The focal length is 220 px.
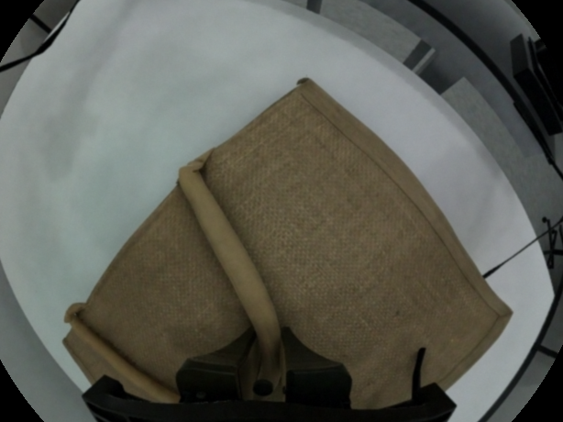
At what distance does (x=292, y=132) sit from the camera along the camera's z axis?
13.8 cm

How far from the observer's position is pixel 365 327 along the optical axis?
127mm

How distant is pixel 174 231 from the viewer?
4.72 inches

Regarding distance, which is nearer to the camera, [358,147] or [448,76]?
[358,147]

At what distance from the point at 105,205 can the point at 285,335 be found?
0.200 m

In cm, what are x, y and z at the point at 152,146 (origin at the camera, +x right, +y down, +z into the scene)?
(-11.8, -5.9, 16.9)

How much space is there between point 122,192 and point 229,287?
0.141m

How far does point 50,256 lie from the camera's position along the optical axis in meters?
0.162

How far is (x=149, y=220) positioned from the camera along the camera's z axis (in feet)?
0.376

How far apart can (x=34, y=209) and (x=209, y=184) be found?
31.4 cm

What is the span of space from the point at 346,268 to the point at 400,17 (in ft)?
0.863

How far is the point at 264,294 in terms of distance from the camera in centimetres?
10.6

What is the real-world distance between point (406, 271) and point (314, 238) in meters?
0.069

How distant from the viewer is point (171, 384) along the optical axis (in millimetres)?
125

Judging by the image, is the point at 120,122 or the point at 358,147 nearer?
the point at 358,147

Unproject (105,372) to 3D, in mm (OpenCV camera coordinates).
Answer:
(-181, 168, 126)

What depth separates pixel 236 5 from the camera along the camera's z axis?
17.6 centimetres

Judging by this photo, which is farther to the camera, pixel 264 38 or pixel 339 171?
pixel 264 38

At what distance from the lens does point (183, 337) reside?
0.124 meters

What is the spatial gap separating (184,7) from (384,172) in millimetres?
314

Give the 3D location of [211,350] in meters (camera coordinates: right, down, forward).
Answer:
(-0.050, 0.100, 0.127)
